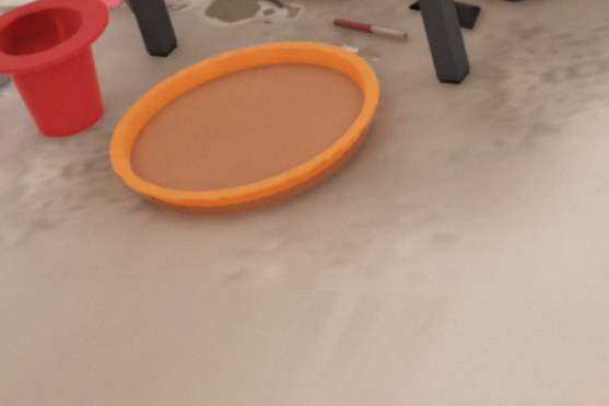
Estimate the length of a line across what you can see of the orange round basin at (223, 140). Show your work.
True span ≈ 45.6 cm
Edge pixels: (116, 172), (378, 85)
Span in pixels = sqrt((378 - 116)^2 + (172 - 85)^2) = 276 px
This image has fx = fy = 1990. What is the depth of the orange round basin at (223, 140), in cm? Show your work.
Depth = focal length * true span / span in pixels = 1990 * 45.6 / 276 = 328.8 cm
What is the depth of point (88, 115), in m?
3.511
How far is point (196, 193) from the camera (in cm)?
315.5
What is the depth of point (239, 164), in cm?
324.8
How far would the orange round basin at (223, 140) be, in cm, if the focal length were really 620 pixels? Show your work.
Depth = focal length * true span / span in pixels = 620 * 45.6 / 276 = 102.4 cm
